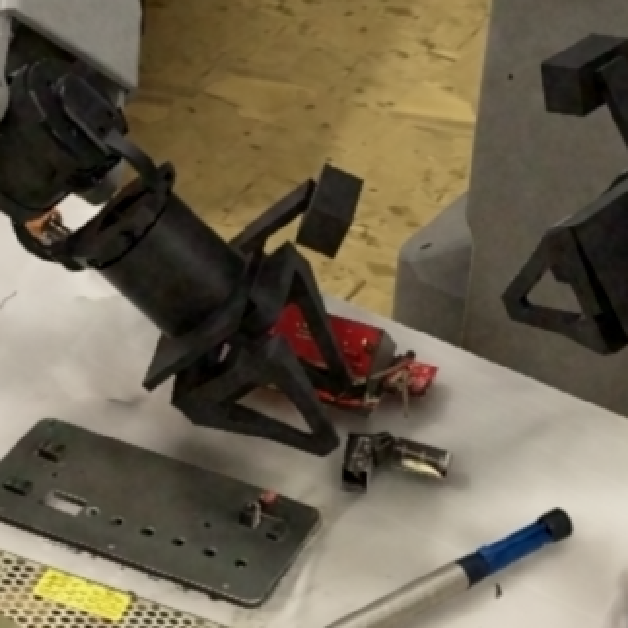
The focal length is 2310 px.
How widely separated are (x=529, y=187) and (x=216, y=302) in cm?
40.1

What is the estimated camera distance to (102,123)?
3.792 ft

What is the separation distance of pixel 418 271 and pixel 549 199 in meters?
0.34

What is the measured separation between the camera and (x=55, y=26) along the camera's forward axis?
118.5cm

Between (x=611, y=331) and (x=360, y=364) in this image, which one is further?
(x=360, y=364)

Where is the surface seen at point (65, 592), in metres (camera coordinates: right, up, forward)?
(-0.113, -0.126, 1.057)

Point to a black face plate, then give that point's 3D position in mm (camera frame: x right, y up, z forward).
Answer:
(78, 465), at (-126, -82, 1255)

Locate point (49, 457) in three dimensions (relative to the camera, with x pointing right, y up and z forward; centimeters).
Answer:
(-14.2, -7.7, 125.6)

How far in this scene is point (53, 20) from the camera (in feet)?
3.89

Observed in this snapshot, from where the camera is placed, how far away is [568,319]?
3.681 ft

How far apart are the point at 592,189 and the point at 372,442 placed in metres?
0.32

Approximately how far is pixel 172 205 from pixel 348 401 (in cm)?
18.6

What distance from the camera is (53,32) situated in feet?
3.88

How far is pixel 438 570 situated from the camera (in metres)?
1.19

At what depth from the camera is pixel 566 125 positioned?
148.9cm

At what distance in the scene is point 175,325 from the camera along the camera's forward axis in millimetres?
1194
